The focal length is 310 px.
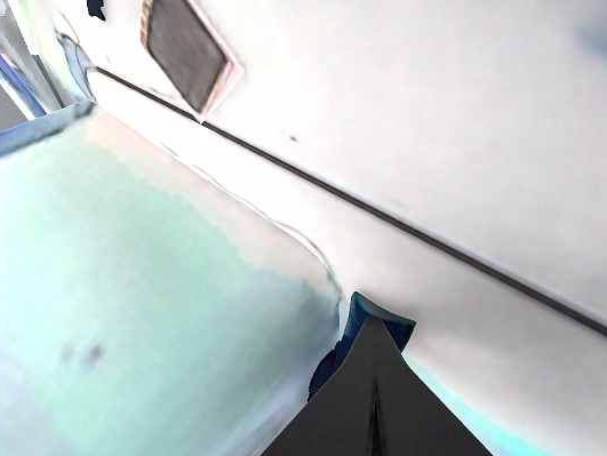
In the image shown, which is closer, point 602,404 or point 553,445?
point 602,404

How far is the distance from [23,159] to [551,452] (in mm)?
217

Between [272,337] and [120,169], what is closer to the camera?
[272,337]

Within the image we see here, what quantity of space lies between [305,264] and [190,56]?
0.072m

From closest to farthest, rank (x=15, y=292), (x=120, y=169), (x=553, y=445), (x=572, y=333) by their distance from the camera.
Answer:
(x=572, y=333), (x=553, y=445), (x=15, y=292), (x=120, y=169)

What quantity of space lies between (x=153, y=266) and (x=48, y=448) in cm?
4.8

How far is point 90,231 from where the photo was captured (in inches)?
4.91

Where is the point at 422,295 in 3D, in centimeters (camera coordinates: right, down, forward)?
(3.4, 1.9, 8.6)

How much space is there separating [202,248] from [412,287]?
73 mm

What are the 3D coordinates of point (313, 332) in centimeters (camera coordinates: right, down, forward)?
(0.6, 3.8, 12.0)

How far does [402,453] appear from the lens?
0.047 meters

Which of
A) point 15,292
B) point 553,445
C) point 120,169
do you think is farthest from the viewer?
point 120,169

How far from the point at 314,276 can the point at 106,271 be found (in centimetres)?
6.7

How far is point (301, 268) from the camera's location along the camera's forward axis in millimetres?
113

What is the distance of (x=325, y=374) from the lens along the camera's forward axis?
6.15 inches

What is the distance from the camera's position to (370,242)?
87 mm

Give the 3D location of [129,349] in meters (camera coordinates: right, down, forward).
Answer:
(-0.047, 0.033, 0.101)

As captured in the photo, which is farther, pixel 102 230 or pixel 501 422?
pixel 102 230

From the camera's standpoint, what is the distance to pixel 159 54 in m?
0.097

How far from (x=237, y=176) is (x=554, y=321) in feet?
0.335

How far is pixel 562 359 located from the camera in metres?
0.065

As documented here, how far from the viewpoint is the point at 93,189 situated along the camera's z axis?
136 mm

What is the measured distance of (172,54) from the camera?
0.092 meters
